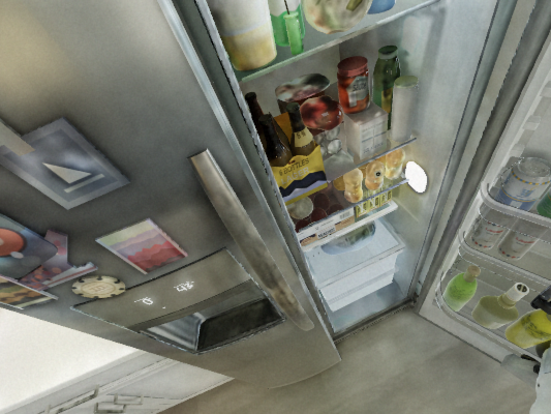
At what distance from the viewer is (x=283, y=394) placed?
1359 mm

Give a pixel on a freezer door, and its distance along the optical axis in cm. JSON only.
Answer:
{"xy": [108, 60], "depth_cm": 20.5}

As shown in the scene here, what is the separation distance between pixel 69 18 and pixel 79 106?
61 mm

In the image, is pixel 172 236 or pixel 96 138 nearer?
pixel 96 138

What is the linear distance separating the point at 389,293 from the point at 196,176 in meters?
1.39

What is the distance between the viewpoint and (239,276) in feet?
1.52

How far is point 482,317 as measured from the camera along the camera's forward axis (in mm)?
747

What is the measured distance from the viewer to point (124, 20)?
19.4 cm

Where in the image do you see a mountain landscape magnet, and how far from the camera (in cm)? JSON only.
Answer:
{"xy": [148, 256], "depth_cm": 35.6}

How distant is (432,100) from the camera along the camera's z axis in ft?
1.98

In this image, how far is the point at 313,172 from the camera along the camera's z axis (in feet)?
2.08

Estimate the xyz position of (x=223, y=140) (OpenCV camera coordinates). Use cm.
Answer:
(-5.4, -7.2, 28.3)

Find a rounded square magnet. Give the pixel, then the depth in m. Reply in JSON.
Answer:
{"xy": [7, 248], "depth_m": 0.295}

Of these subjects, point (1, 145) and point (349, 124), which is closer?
point (1, 145)

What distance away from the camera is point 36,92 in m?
0.20

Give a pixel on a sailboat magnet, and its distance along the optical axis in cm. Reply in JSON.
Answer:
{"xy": [80, 174], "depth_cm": 25.3}

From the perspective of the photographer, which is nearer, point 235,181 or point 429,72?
point 235,181

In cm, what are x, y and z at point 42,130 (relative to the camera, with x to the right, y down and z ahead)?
(-18.5, -6.1, 22.0)

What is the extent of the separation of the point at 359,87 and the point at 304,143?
20.4 cm

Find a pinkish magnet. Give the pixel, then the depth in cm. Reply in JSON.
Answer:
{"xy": [42, 274], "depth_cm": 33.8}

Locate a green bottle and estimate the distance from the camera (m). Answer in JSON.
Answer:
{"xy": [465, 283], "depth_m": 0.688}

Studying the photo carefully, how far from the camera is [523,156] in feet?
1.68

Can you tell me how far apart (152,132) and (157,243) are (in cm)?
15.3
